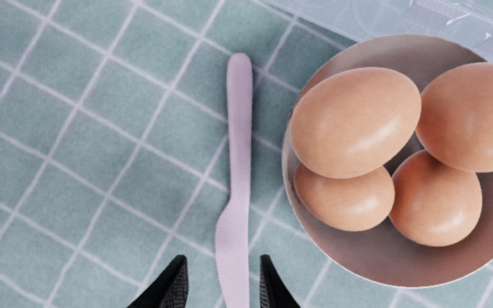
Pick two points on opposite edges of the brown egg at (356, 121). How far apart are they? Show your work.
Actual size ≈ 3.9 cm
Edges: (333, 75), (379, 167)
Size in the image = √((379 − 333)² + (167 − 75)²) = 103 px
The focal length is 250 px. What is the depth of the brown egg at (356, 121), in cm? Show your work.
Distance = focal length × actual size / size in the image = 250 × 3.9 / 103 = 9.5 cm
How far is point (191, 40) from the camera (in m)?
0.167
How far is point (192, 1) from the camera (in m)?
0.168
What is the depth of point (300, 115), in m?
0.103
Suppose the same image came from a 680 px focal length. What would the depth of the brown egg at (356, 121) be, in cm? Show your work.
Distance = focal length × actual size / size in the image = 680 × 3.9 / 103 = 25.7 cm
